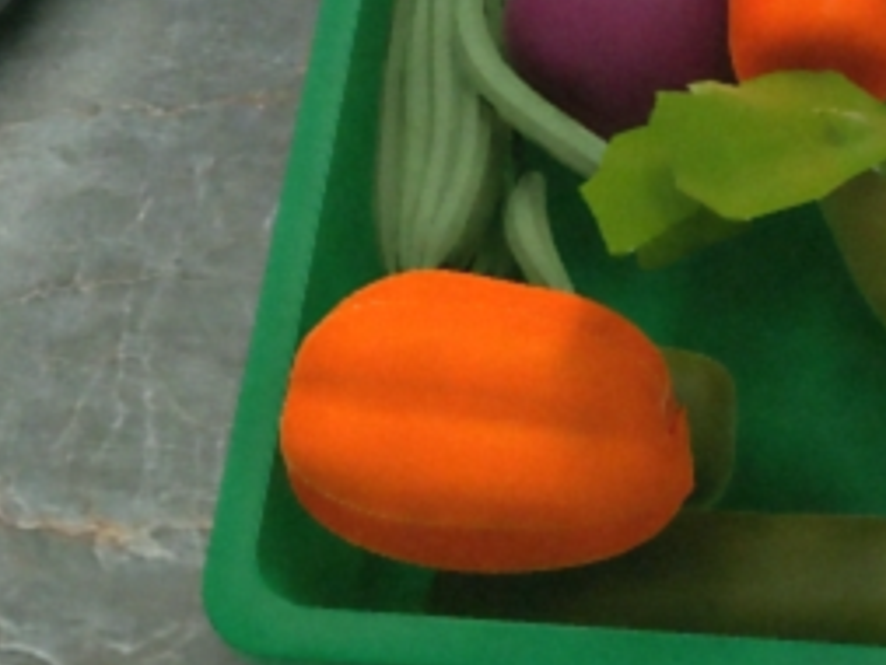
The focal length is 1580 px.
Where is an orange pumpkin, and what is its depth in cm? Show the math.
Location: (534, 435)
Edge pixels: (287, 389), (693, 466)
Apparent size = √((693 − 287)² + (466 − 389)²) = 413 px
Actual size ≈ 8.0 cm
Distance = focal length × actual size / apparent size = 1580 × 8.0 / 413 = 30.6 cm
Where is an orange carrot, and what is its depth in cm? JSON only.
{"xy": [824, 68], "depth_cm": 31.3}
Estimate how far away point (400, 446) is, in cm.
29.2
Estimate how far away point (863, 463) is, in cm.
36.0
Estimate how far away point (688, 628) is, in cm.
31.4
